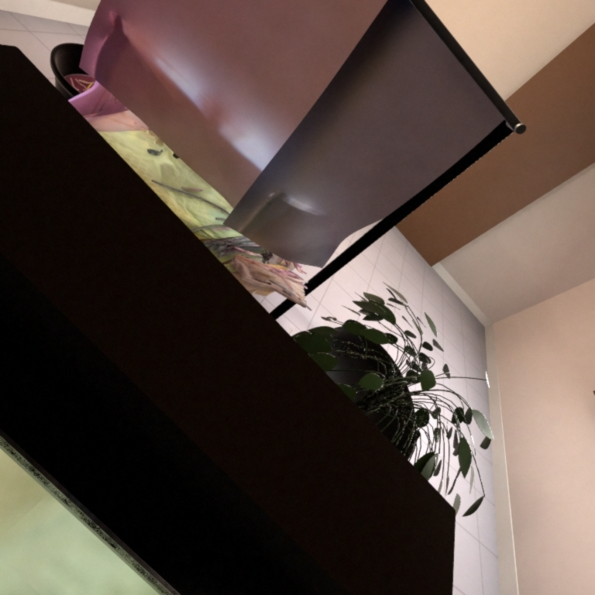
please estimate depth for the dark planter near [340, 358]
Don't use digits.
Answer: One hundred four centimetres.
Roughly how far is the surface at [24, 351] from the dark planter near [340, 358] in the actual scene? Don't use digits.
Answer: Seventy-nine centimetres.
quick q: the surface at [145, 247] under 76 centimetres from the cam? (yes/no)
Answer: Yes.
